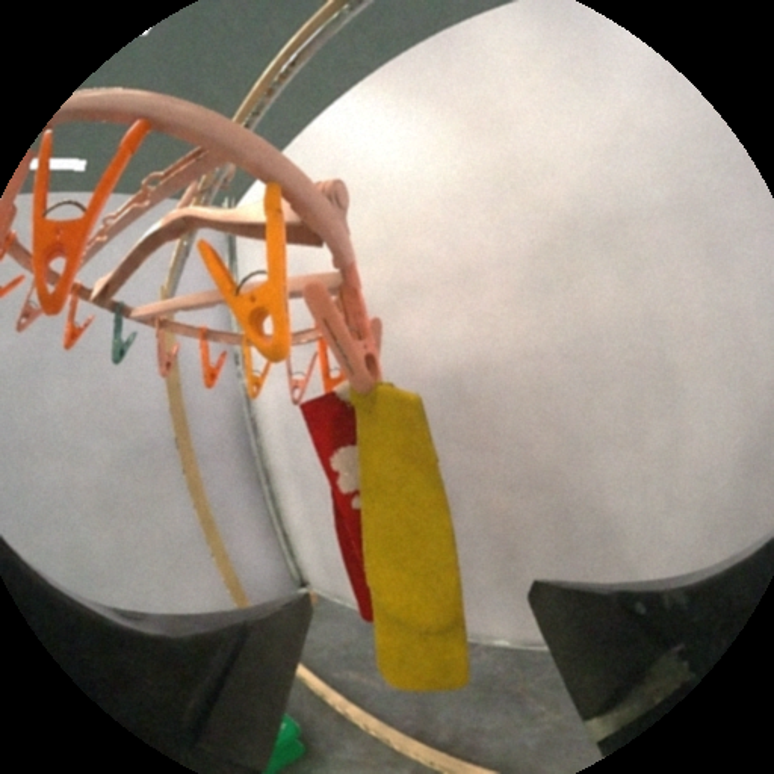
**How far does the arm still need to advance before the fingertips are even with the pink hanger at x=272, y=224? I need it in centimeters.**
2.8

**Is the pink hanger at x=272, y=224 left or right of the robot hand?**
left

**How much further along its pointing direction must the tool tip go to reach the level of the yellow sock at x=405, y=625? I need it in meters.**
0.045

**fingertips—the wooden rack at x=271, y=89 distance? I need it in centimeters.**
28.1

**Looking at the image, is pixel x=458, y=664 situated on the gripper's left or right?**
right

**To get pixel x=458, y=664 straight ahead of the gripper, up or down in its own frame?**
down

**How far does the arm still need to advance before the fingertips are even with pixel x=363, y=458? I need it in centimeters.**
7.7

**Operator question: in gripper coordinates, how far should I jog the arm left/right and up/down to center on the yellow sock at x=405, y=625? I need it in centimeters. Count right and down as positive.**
[-0.1, 9.6]

